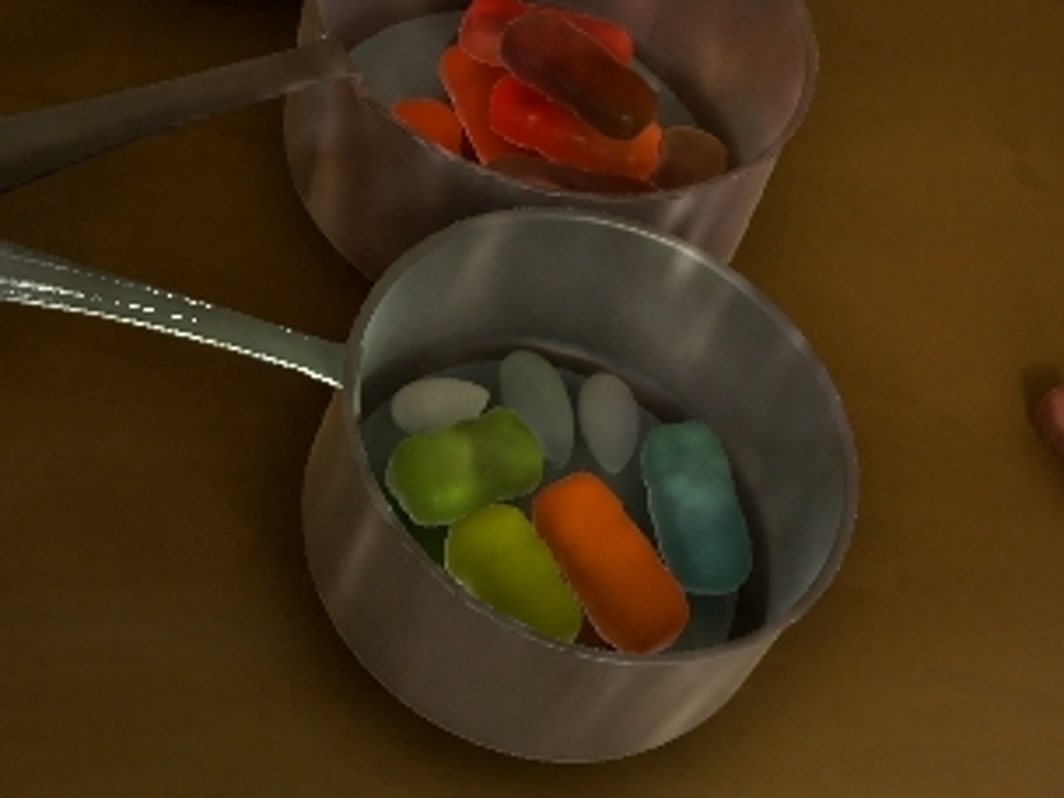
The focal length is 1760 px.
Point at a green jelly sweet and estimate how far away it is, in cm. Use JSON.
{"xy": [421, 470], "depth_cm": 20.9}
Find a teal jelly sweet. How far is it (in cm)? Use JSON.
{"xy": [687, 509], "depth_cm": 21.7}
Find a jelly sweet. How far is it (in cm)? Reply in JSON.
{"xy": [547, 50], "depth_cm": 23.8}
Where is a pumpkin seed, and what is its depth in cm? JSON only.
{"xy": [617, 411], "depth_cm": 23.0}
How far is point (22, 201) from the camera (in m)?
0.24
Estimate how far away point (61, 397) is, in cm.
21.9
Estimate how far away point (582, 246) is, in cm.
22.1
